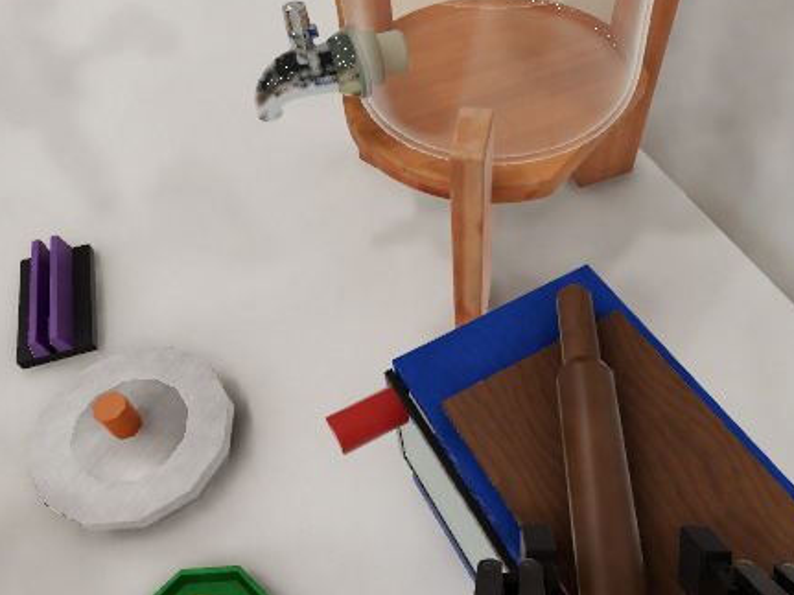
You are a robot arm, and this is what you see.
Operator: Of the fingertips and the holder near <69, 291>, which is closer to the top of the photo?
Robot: the holder near <69, 291>
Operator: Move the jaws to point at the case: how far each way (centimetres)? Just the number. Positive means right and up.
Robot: -6, 4
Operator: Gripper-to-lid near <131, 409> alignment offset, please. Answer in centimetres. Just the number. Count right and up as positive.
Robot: -21, 1
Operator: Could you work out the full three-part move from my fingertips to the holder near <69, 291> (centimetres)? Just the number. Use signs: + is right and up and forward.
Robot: -29, 6, 22
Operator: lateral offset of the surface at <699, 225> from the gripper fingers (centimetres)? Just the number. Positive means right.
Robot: 11
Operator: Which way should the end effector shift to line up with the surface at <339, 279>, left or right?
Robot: left
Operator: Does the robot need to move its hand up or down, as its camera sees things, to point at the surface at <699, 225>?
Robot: up
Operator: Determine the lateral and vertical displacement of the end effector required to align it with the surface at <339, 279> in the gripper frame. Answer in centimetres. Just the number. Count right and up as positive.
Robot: -12, 7
